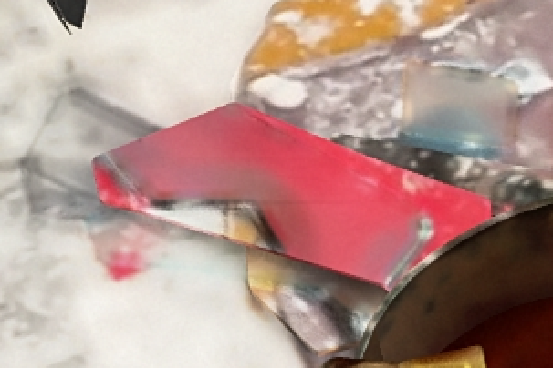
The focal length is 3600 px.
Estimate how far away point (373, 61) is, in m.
1.34
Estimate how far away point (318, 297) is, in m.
1.29
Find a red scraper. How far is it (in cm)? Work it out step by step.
Position in the image: (245, 155)
Edge pixels: (271, 253), (308, 132)
Span in pixels = √((308 − 271)² + (253 − 132)²) = 127 px
Actual span ≈ 4.8 cm
Distance = focal length × actual span ÷ span in pixels = 3600 × 4.8 ÷ 127 = 136.1 cm
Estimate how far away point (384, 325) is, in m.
1.22
